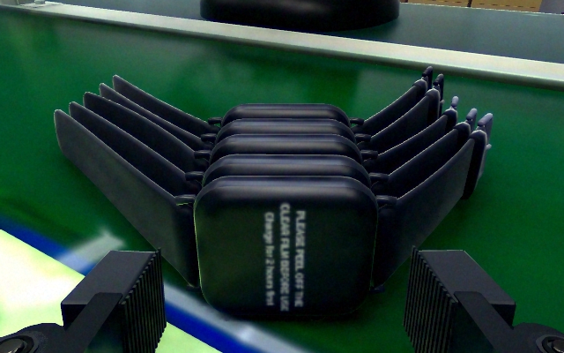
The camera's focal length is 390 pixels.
(1) So which is further, the point at <389, 135> or the black smartwatch at <307, 252>?
Solution: the point at <389, 135>
(2) Check which of the point at <276, 336> and the point at <21, 27> is farther from the camera.
Solution: the point at <21, 27>
(3) What's the z-distance of the point at <313, 8> from the camera?
Solution: 0.382 meters
(4) The point at <541, 131> and the point at <534, 229>: which of them is farther from the lens?
Solution: the point at <541, 131>
(5) Depth of the point at <198, 165> from the viewer?
Solution: 0.110 meters
(6) need distance the black smartwatch at <307, 252> to the point at <198, 165>
Solution: 0.041 meters
